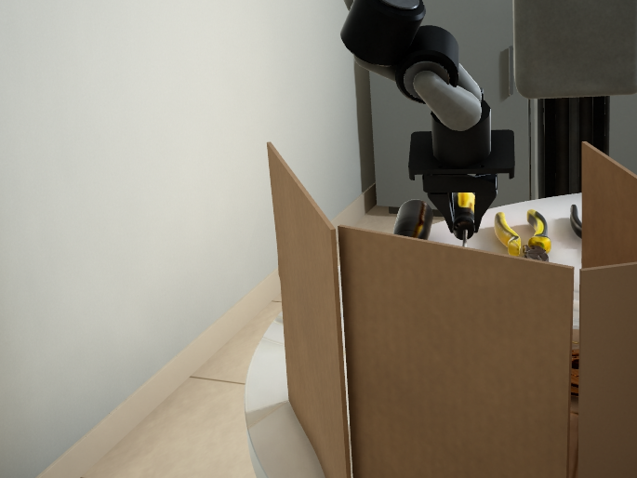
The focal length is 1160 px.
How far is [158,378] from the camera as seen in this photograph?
8.583ft

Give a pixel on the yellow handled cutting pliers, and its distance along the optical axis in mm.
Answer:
(543, 245), 1173 mm

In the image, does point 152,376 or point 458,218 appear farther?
point 152,376

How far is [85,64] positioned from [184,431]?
0.811 metres

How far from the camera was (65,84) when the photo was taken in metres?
2.227

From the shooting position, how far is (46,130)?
7.154 feet

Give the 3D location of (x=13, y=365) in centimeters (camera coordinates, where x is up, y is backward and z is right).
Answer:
(-23.5, -214.1, -56.5)

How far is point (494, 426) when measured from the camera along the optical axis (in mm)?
643

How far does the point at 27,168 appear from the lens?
2.137 metres

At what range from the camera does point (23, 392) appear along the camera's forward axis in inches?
85.65

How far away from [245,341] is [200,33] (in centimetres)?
77.4

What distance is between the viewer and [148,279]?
2.561 meters

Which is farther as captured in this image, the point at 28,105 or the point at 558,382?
the point at 28,105

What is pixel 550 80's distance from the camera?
1.505 m

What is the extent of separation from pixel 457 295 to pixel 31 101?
1644 millimetres

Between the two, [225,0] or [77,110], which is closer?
[77,110]

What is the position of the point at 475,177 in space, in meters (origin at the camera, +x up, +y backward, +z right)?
(0.060, -1.117, 0.152)

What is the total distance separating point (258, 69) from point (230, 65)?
162 mm
